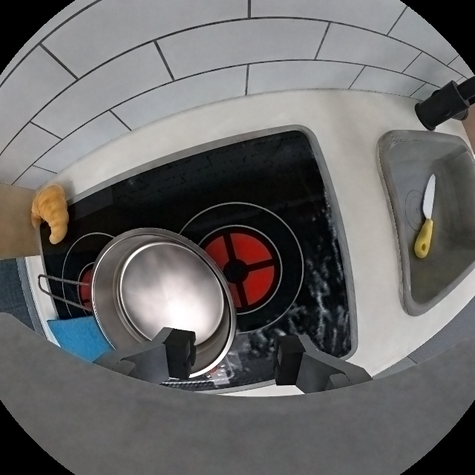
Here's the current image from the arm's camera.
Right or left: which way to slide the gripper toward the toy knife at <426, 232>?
right
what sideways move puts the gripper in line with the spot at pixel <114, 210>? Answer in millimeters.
93 to the left
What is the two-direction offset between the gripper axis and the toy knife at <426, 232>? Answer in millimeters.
252 to the right, 56 up
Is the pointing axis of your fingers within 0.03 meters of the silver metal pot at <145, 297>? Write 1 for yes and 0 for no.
0
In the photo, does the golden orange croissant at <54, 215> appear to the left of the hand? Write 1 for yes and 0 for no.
1
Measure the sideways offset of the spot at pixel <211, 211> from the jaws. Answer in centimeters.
1.7 to the left
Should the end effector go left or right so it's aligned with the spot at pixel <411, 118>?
right
